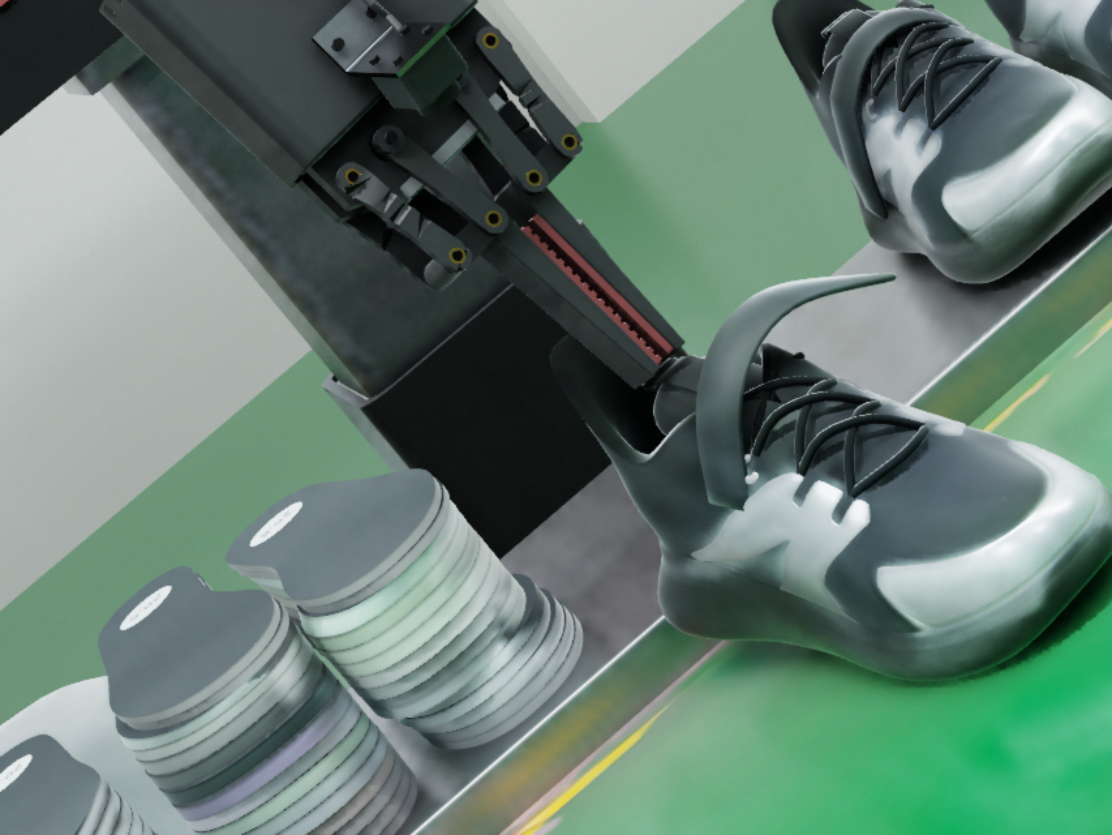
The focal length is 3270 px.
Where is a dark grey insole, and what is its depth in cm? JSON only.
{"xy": [176, 664], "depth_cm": 130.8}
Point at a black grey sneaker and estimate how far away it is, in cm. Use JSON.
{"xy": [776, 491], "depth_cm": 112.7}
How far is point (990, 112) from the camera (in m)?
1.326
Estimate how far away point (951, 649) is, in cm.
108.4
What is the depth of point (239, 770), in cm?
125.5
